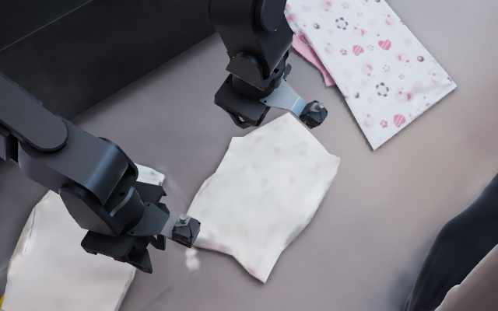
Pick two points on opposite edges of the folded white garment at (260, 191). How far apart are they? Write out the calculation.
Actual size: about 16.0 cm
Edge pixels: (219, 165), (308, 222)
Apparent size = sqrt((308 - 219)^2 + (222 - 165)^2) = 106 px
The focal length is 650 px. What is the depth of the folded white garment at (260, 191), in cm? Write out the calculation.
Depth = focal length * actual size / apparent size = 650 * 16.0 / 106 = 98.1 cm
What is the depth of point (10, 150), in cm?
70.0
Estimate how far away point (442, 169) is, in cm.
98.5
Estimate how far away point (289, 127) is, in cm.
101.5
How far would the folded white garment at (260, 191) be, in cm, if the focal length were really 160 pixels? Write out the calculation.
Depth = focal length * actual size / apparent size = 160 * 16.0 / 106 = 24.2 cm
